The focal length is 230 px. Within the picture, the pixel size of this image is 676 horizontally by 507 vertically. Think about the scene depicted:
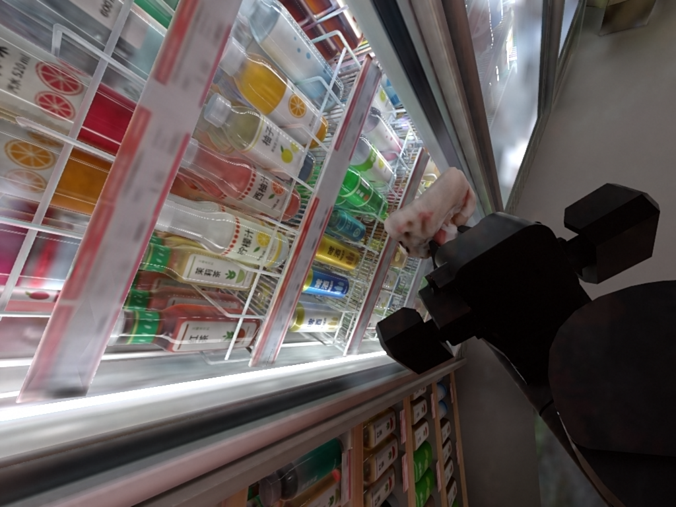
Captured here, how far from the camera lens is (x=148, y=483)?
0.691 feet

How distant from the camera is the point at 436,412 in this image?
988mm

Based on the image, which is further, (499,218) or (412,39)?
(412,39)

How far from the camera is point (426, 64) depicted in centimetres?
36.5

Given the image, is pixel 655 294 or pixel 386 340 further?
pixel 386 340

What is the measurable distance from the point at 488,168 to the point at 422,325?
65.0cm

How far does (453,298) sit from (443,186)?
12.2cm

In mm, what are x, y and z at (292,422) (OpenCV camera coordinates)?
(-66, 245, 340)

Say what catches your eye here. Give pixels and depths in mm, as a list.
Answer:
- glass door (558, 28): 824 mm

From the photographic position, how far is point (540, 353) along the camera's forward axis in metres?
0.12

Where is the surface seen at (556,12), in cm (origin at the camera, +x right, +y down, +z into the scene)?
(73.5, -80.9, 78.5)

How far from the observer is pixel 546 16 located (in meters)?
0.77

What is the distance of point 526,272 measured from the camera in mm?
112

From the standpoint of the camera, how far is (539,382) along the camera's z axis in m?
0.12

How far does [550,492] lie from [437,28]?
686mm

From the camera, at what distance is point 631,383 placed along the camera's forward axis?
2.05 inches

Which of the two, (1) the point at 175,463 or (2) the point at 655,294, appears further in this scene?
(1) the point at 175,463

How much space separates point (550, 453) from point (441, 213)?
0.54 m
